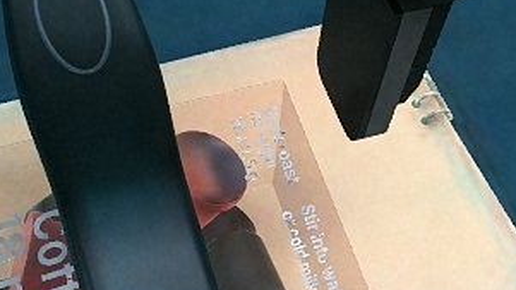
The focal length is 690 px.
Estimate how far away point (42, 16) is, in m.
0.150
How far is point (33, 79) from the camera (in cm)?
14.3
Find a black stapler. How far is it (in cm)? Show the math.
Pixel: (96, 141)
Edges: (62, 221), (188, 185)
Size in pixels = sqrt((188 - 62)^2 + (221 - 185)^2) = 131 px
True size: about 2.5 cm
Depth = focal length * true size / size in pixels = 690 * 2.5 / 131 = 13.2 cm
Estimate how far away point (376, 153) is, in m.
0.290
